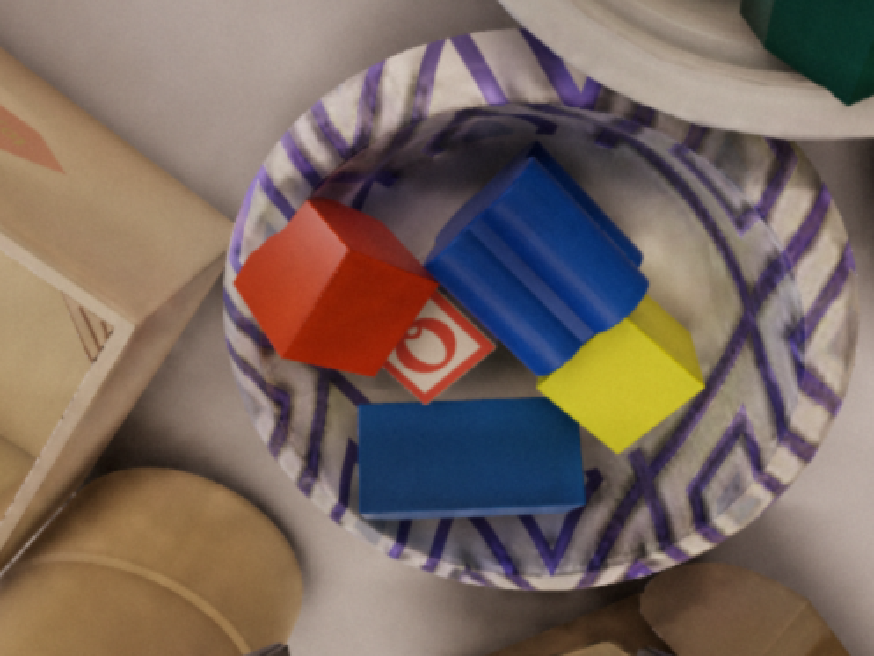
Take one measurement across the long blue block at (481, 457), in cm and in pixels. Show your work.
Actual size ≈ 5.8 cm
Edges: (359, 462), (581, 454)
Apparent size = √((581 - 359)² + (462 - 454)²) = 222 px
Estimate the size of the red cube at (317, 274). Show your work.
Actual size ≈ 3.8 cm
Edges: (278, 232), (391, 353)
Apparent size = √((391 - 278)² + (353 - 232)²) = 166 px
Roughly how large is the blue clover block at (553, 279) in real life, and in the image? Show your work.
Actual size ≈ 4.7 cm
Edges: (473, 196), (604, 332)
Apparent size = √((604 - 473)² + (332 - 196)²) = 189 px
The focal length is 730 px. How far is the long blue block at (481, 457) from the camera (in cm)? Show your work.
Depth = focal length × actual size / apparent size = 730 × 5.8 / 222 = 19.1 cm
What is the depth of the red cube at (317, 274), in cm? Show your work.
Depth = focal length × actual size / apparent size = 730 × 3.8 / 166 = 16.7 cm
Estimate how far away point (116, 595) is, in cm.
20.9
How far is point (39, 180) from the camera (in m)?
0.169
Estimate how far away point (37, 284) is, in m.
0.226
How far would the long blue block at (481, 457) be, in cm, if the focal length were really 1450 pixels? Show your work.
Depth = focal length × actual size / apparent size = 1450 × 5.8 / 222 = 37.9 cm
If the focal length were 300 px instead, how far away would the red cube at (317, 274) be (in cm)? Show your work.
Depth = focal length × actual size / apparent size = 300 × 3.8 / 166 = 6.9 cm
